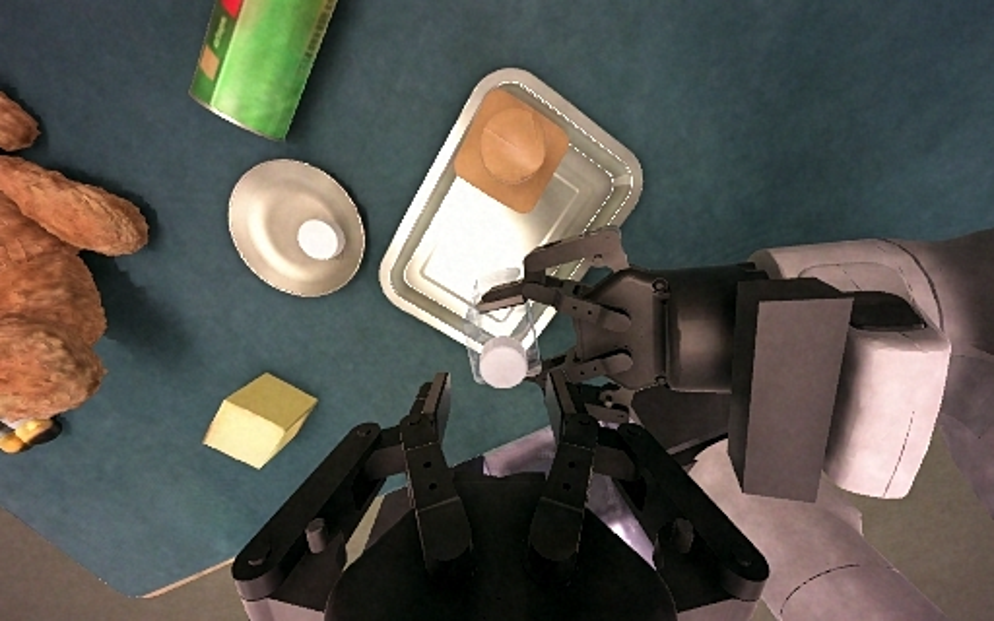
the green chips can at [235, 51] along-axis offset from the fingertips:
13.1cm
the round plate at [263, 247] along-axis offset from the fingertips:
19.1cm
the yellow cube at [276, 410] along-axis offset from the fingertips:
15.1cm
the point at [678, 125] along-axis offset from the fingertips:
19.4cm
the point at [789, 616] along-axis offset from the fingertips:
2.9cm
